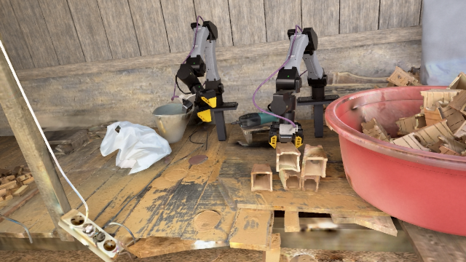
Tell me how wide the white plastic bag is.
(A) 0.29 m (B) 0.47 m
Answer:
(A)
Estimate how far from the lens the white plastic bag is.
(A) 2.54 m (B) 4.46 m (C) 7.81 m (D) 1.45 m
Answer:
(D)
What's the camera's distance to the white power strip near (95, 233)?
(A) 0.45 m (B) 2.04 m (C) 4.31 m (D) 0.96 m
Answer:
(D)
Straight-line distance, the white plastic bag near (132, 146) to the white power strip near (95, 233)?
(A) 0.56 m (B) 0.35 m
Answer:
(A)
